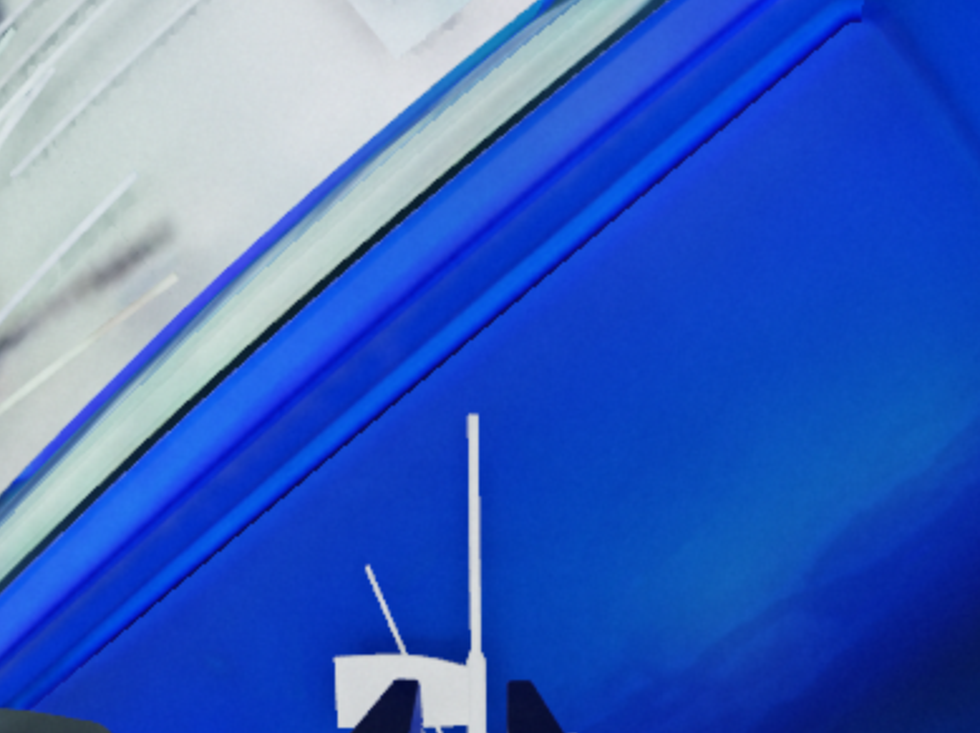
1. Determine if the spot at pixel (x=822, y=656) is positioned left of the end effector. Yes or no?
no
2. How much more forward travel do the fingers need to be level with the spot at pixel (x=822, y=656)?
37 millimetres
